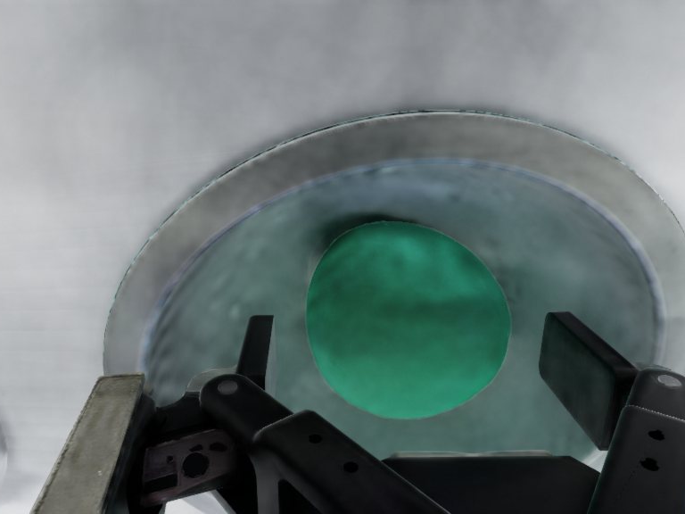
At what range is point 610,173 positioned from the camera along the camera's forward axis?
11.6cm

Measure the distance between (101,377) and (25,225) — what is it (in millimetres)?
39

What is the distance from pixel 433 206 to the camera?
7.33 inches

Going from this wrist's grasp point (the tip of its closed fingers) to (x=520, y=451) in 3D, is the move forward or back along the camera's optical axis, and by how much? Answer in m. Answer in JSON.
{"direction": "back", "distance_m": 0.072}

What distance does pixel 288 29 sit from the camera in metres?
0.10

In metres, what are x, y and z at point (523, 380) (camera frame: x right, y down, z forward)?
(0.067, 0.046, 0.199)

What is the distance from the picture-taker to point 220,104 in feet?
0.34

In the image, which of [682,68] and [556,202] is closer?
[682,68]

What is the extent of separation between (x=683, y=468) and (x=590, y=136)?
66 millimetres

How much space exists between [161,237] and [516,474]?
85 millimetres

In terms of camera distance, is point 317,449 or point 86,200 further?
point 86,200

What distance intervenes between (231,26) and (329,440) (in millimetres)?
76

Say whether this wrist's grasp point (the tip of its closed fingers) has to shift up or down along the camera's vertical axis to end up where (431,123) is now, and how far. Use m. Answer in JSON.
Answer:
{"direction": "up", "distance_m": 0.049}

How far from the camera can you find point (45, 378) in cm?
14.0

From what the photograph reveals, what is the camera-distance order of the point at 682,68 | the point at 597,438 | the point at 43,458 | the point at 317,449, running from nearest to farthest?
the point at 317,449, the point at 682,68, the point at 597,438, the point at 43,458

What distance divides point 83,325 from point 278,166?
6.8 cm

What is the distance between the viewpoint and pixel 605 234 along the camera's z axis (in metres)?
0.14

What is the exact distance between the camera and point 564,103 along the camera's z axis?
0.11 metres

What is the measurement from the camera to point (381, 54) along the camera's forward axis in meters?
0.10

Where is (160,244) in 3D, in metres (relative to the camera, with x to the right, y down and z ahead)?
(-0.041, -0.003, 0.116)

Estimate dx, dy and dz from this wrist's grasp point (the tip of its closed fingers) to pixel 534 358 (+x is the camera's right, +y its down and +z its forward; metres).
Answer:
(0.052, 0.015, 0.025)

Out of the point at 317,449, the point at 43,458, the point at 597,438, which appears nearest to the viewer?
the point at 317,449

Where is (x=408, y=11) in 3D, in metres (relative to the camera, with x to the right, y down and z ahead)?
(0.012, -0.045, 0.097)

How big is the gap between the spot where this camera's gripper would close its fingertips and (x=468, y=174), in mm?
52

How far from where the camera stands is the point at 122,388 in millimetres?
103

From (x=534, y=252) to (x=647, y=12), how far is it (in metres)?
0.09

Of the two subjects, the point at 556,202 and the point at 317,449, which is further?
the point at 556,202
